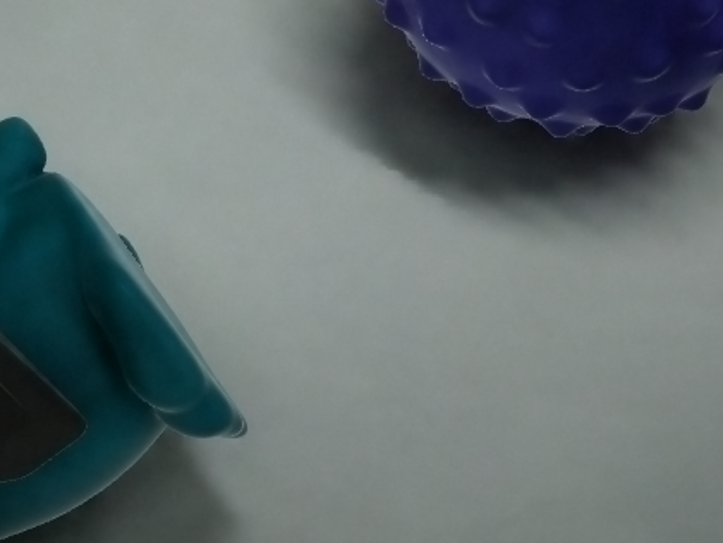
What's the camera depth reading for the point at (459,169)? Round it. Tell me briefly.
Depth: 36 cm.

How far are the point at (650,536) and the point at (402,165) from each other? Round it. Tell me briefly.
I get 9 cm.

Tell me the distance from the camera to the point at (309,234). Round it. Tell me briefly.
I'd estimate 35 cm.

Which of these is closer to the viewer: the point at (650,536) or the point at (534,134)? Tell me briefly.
The point at (650,536) is closest.

